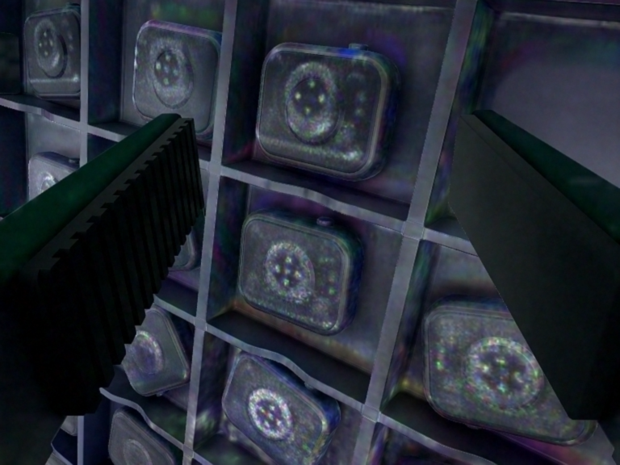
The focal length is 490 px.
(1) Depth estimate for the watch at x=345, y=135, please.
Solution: 15.1 centimeters
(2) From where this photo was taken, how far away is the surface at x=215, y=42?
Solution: 17.2 centimeters
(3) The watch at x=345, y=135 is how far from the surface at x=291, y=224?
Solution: 3.7 centimeters
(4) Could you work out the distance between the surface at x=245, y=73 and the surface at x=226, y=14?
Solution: 1.9 centimeters
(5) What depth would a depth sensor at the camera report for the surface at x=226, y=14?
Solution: 16.1 centimeters
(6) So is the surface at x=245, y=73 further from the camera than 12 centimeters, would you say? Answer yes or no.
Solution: Yes
